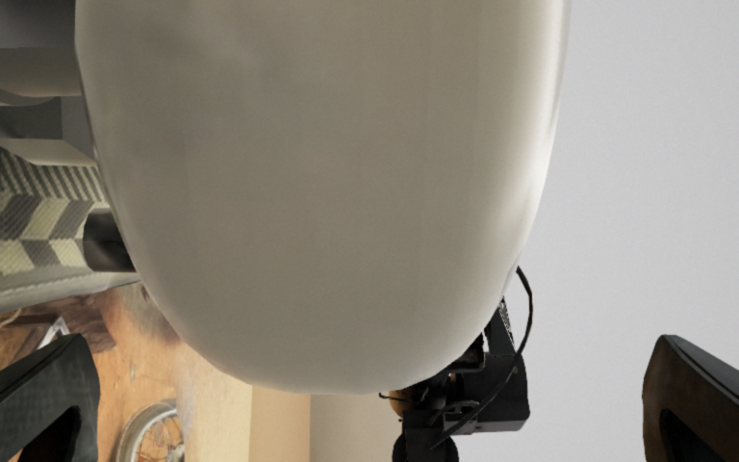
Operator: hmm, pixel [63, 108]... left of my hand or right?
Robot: Left
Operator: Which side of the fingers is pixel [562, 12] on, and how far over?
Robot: Right by 3.0 centimetres
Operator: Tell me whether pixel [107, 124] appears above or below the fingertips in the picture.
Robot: Above
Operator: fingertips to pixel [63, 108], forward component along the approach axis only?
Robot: 7.0 centimetres
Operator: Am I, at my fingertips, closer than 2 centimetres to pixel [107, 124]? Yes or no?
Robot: No
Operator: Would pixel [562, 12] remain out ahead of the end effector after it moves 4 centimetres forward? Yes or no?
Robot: No
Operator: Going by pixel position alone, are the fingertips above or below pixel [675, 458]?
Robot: Above
